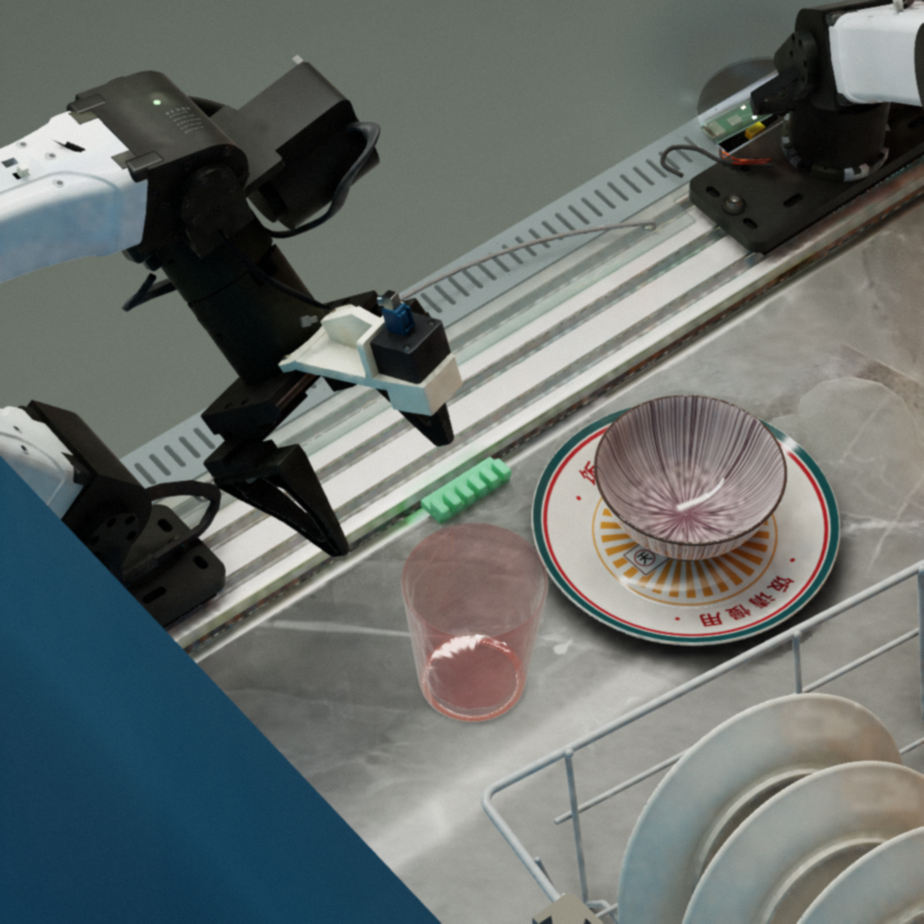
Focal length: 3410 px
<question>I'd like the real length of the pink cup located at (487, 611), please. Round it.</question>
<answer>0.1m.</answer>
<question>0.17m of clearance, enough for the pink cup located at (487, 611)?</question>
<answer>Yes.</answer>
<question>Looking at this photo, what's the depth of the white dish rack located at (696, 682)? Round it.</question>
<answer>1.8m.</answer>
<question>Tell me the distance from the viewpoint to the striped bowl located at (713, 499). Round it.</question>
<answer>2.0m.</answer>
